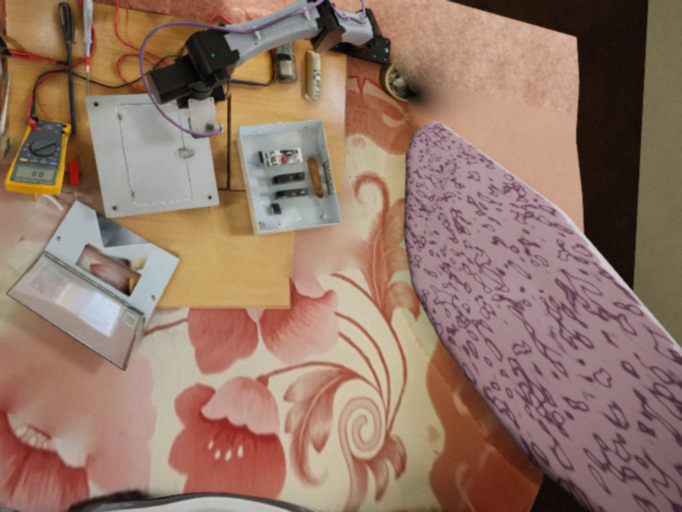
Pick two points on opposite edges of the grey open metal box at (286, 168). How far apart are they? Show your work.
Real size ≈ 26.4 cm
Edge pixels: (277, 121), (298, 230)
Size in the image = √((298 − 277)² + (230 − 121)²) = 111 px
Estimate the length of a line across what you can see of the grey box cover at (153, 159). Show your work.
Real size ≈ 26.4 cm
Edge pixels: (143, 93), (162, 211)
Size in the image = √((162 − 143)² + (211 − 93)²) = 120 px
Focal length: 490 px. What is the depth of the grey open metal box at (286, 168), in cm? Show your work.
Depth = focal length × real size ÷ size in the image = 490 × 26.4 ÷ 111 = 116.5 cm
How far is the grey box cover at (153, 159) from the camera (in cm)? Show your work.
Depth = focal length × real size ÷ size in the image = 490 × 26.4 ÷ 120 = 107.8 cm
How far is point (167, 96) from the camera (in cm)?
88.3
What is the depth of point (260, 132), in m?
1.211
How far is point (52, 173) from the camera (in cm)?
97.8
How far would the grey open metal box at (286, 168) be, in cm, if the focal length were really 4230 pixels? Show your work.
Depth = focal length × real size ÷ size in the image = 4230 × 26.4 ÷ 111 = 1006.1 cm
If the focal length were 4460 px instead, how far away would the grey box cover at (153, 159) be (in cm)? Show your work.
Depth = focal length × real size ÷ size in the image = 4460 × 26.4 ÷ 120 = 981.2 cm
